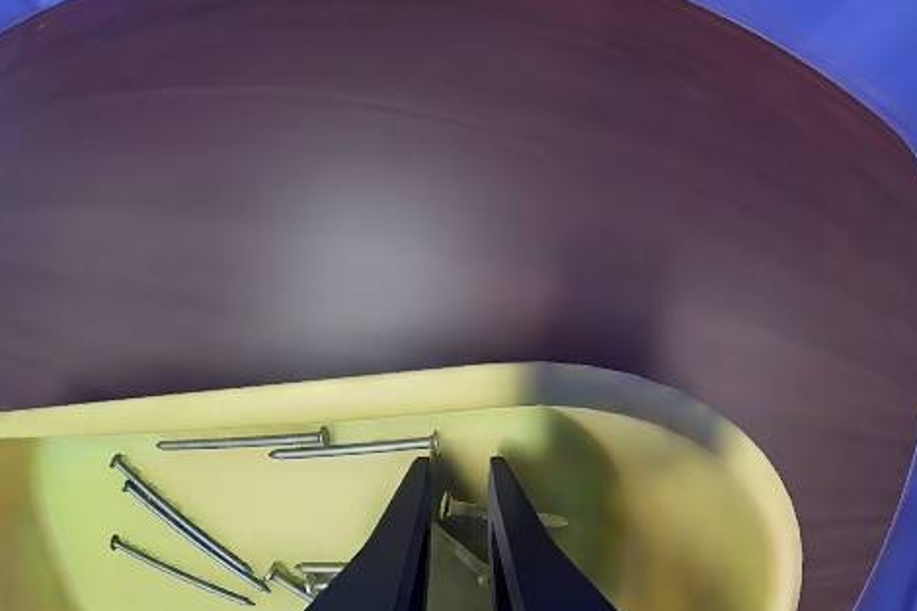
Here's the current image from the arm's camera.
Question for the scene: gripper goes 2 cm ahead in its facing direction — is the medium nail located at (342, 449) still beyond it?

no

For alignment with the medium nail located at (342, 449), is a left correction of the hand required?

yes

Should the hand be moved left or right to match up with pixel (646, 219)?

right

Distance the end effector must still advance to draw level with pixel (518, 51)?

7.2 cm

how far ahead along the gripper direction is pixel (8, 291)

4.1 cm

